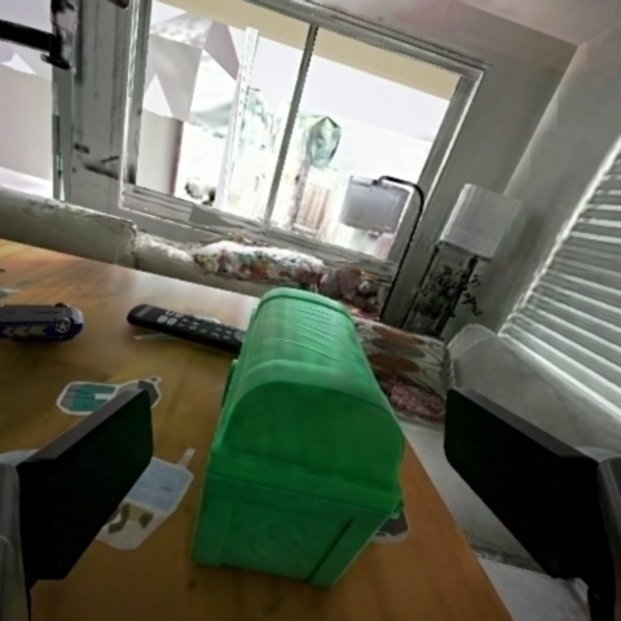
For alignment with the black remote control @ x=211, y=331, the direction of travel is left.
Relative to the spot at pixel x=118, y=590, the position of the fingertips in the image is higher.
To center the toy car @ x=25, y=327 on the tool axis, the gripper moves 193 mm left and 7 mm up.
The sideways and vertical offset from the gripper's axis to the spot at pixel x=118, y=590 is 71 mm left and 83 mm down.
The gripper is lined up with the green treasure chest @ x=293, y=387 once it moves 1 mm left and 1 mm up.
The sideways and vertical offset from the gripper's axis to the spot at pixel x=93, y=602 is 78 mm left and 83 mm down.
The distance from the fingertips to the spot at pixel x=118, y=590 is 110 mm.
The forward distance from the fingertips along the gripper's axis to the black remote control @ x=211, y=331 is 197 mm.
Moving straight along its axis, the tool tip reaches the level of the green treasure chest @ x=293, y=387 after 13 mm.
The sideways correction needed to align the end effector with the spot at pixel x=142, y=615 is 59 mm left.
